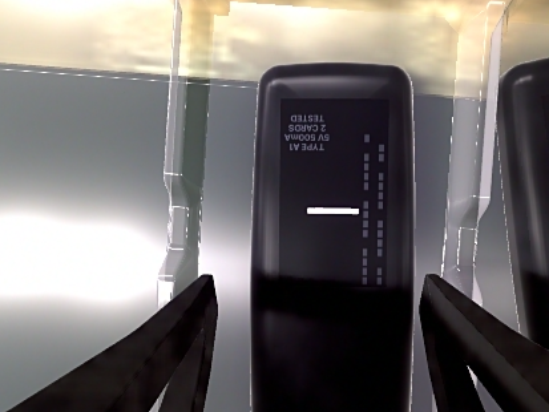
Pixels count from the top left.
**i need the depth for pixel (375, 109)
Tell me briefly.**
Depth: 0.114 m.

**In the actual world, pixel (370, 273) is how far from pixel (548, 153)? Tell me briefly.**
About 0.060 m.

**Measure the straight-line distance from pixel (274, 324) to pixel (202, 347). Tell me briefly.**
About 0.022 m.

**I want to know how far pixel (274, 324) is from the camera. Tell me briefly.**
Roughly 0.118 m.

**How far away from the viewer does pixel (202, 347) sit? Tell me briefly.**
Close to 0.106 m.

**Depth to pixel (548, 153), please. Answer in a sentence.**
I'd estimate 0.111 m.

